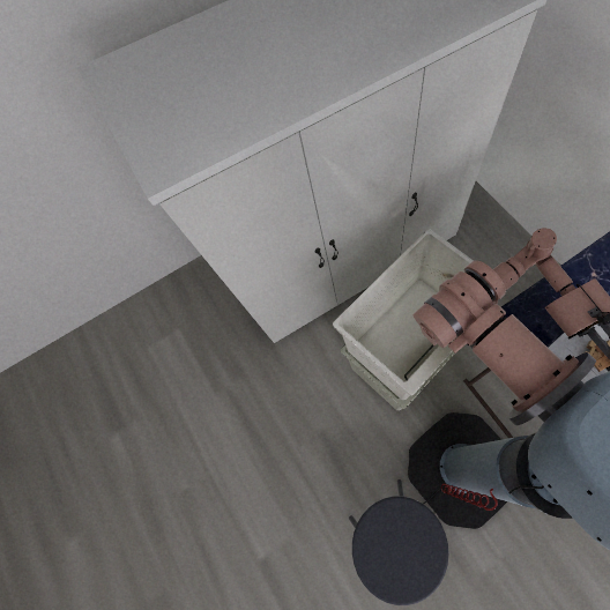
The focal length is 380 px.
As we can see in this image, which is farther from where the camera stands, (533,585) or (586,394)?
(533,585)

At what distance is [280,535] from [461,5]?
6.591ft

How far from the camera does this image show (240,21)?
1139 mm

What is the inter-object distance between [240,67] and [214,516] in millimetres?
1735

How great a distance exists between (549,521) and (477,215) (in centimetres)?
160.1

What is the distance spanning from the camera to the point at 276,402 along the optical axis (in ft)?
6.19

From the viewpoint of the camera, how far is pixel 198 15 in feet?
3.85

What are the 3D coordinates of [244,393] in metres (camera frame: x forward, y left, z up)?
(1.936, 0.287, -0.456)

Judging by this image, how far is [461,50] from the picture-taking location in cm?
103.4

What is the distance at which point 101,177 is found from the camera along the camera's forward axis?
1.67m

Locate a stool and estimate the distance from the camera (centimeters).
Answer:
[417, 543], 114.6 centimeters

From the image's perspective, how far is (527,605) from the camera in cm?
135.3

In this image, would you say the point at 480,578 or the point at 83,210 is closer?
the point at 480,578

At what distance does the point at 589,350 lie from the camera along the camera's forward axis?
99.7 centimetres

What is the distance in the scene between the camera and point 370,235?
5.187 feet

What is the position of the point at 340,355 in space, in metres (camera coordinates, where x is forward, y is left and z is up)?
(1.925, -0.197, -0.268)

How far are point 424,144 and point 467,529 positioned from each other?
157.0cm

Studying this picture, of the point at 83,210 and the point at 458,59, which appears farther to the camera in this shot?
the point at 83,210
